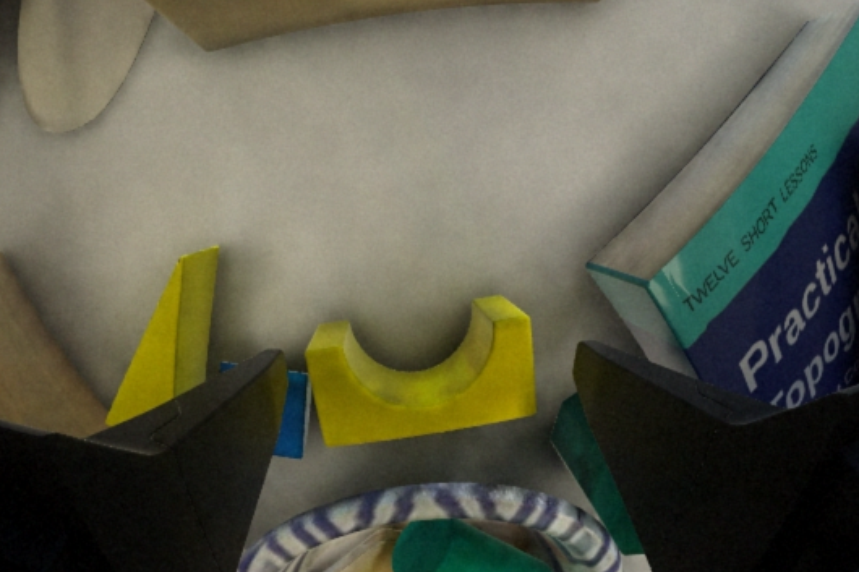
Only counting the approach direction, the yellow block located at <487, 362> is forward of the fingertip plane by 0.9 centimeters.
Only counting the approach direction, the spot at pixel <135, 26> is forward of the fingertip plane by 5.2 centimeters.
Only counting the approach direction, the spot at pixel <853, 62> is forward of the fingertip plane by 1.5 centimeters.
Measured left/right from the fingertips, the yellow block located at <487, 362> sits 1.5 centimeters to the right.
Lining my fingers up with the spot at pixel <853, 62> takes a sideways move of 15.8 centimeters to the right.
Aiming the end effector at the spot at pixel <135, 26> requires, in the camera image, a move up.
